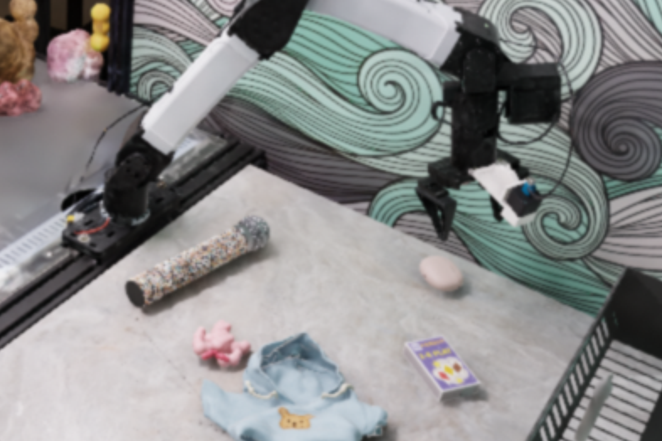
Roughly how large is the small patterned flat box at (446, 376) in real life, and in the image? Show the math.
Physical size ≈ 9.1 cm
Edges: (420, 340), (462, 397)
Apparent size = √((462 − 420)² + (397 − 340)²) = 71 px
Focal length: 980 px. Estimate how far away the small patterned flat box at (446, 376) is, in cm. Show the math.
Distance from the camera = focal length × physical size ÷ apparent size = 980 × 9.1 ÷ 71 = 125.6 cm
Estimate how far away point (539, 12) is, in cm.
125.4
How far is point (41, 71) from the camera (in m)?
1.742
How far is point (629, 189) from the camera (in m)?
1.292
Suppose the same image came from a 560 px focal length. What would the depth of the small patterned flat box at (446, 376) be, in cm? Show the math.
Distance from the camera = focal length × physical size ÷ apparent size = 560 × 9.1 ÷ 71 = 71.8 cm
